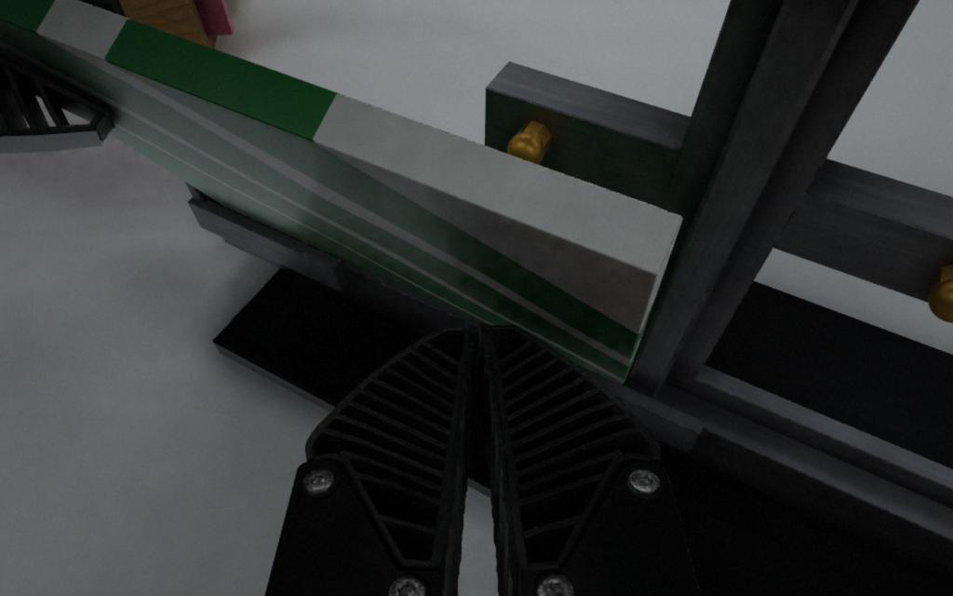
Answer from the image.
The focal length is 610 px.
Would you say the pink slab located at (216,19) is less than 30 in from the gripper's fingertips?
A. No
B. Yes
B. Yes
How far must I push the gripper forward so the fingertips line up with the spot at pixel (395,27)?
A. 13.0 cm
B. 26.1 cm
B. 26.1 cm
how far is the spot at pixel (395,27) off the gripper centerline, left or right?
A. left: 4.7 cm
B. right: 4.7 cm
A. left: 4.7 cm
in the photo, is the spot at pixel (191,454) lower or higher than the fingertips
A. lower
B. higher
A. lower
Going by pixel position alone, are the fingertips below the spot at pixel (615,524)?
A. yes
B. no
B. no
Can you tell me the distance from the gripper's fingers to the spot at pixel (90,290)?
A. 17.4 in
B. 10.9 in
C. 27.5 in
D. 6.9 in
D. 6.9 in
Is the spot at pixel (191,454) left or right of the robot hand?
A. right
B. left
B. left
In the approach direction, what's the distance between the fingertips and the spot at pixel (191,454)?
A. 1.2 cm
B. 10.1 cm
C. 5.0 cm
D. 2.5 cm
D. 2.5 cm
